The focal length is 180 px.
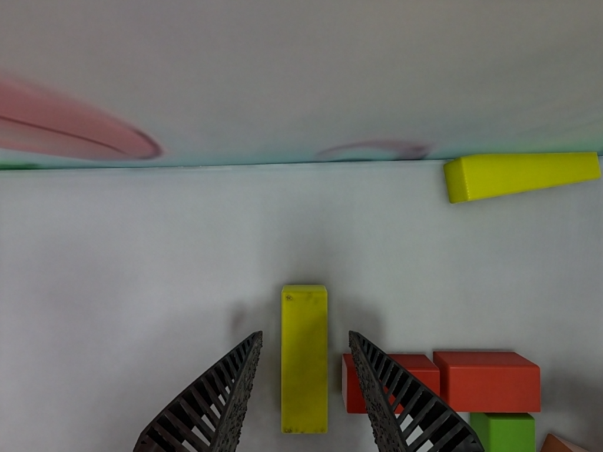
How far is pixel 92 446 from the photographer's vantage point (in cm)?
12.8

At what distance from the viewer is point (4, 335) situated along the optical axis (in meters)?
0.13

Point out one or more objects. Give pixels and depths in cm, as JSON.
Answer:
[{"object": "long yellow block", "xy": [295, 341], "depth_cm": 11.5}, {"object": "light red block", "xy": [467, 373], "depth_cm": 11.5}]

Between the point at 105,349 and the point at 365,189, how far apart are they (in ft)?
0.74

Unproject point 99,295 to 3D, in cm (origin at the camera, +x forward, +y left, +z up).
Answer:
(13.0, 14.9, -5.1)

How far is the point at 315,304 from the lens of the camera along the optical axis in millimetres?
115

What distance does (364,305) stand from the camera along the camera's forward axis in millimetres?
131

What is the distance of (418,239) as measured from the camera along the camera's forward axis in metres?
0.13

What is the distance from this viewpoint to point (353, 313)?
0.428ft

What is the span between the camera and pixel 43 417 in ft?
0.42

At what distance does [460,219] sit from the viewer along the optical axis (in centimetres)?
13.2

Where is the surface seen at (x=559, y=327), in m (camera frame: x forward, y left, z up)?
(0.131, -0.191, -0.075)

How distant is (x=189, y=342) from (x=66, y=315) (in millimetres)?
93

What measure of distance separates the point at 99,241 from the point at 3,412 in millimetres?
142

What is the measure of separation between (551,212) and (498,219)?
0.04 meters
